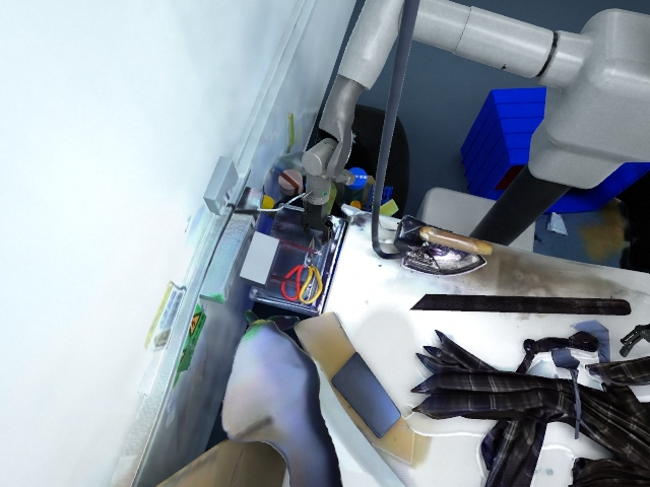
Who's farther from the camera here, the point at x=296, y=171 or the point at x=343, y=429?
The point at x=296, y=171.
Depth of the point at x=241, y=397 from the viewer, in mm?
874 millimeters.
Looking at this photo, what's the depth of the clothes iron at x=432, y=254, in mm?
1147 millimeters.
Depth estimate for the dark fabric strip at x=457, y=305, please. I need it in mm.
1127 millimeters.
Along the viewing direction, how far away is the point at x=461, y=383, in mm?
1018 millimeters.
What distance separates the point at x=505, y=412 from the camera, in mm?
992 millimeters.
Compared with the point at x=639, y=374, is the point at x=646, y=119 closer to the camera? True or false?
True.
